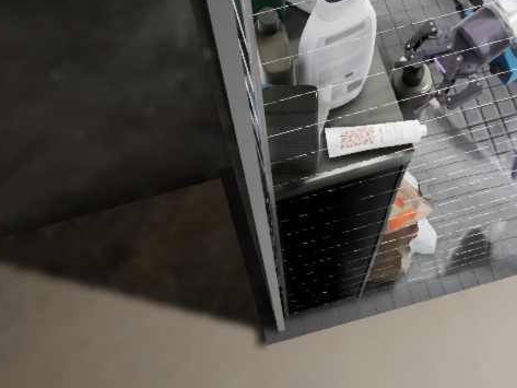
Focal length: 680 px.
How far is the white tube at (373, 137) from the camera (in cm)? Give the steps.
Real span ≈ 13.6 cm
Opposite edges: (326, 142), (426, 133)
Span in the image = √((426 − 326)² + (142 − 133)²) = 100 px
Depth = focal length × real span ÷ span in the image = 680 × 13.6 ÷ 100 = 92.5 cm
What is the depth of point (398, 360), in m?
1.860
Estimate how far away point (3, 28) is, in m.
1.158
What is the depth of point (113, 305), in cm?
191.4
